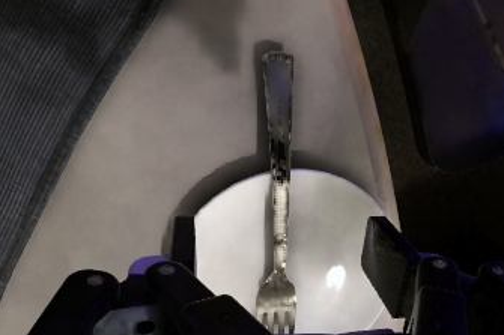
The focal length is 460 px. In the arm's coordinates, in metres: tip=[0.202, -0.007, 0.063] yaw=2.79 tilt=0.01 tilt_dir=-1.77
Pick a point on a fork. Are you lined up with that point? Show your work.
Fork: pixel (279, 62)
Spot straight below the gripper: (251, 166)
Offset right in the image ≈ 0.011 m
Offset up in the image ≈ 0.058 m
Image right, in the arm's axes = (cos(yaw), sin(yaw)) = (cos(2.79), sin(2.79)) = (-0.939, 0.344)
Image up, in the arm's axes = (-sin(yaw), cos(yaw)) = (-0.344, -0.939)
Move = offset right × image right + offset up × image up = 0.011 × (-0.939, 0.344) + 0.058 × (-0.344, -0.939) = (-0.030, -0.051) m
Goal = tip + move = (0.202, -0.007) + (-0.030, -0.051) = (0.172, -0.058) m
Length of the move = √((-0.030)² + (-0.051)²) = 0.059 m
Lined up (within 0.02 m)? 0.059 ≥ 0.02, so no
